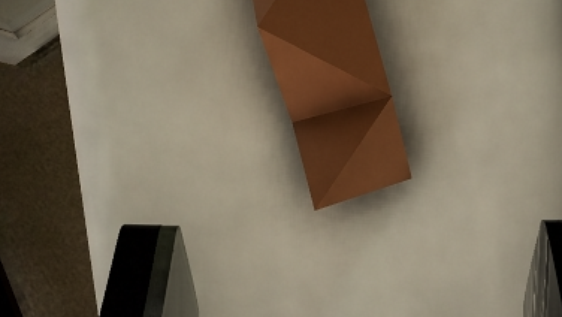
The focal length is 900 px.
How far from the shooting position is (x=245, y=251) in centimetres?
18.1

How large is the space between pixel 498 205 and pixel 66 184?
51.00 inches

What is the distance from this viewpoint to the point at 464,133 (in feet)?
0.582

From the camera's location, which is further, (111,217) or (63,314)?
(63,314)

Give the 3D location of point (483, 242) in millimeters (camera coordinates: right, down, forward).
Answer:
(41, 17, 177)

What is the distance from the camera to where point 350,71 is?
6.12 inches

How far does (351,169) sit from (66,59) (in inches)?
2.66

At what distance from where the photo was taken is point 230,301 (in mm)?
182

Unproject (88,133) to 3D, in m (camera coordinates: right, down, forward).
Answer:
(-0.039, -0.005, 0.185)

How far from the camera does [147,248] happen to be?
0.109 metres

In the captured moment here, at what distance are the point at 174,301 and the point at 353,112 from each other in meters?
0.065

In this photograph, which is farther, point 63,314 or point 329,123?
point 63,314

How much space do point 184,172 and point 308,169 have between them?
0.030 m

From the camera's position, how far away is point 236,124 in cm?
18.1

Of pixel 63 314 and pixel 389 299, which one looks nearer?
pixel 389 299

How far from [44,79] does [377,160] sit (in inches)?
51.83

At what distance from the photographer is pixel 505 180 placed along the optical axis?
0.581 ft

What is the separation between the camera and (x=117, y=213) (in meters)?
0.184

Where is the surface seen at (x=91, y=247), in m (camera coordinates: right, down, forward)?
(-0.039, 0.018, 0.188)

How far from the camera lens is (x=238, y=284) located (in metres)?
0.182

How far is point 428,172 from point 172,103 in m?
0.053
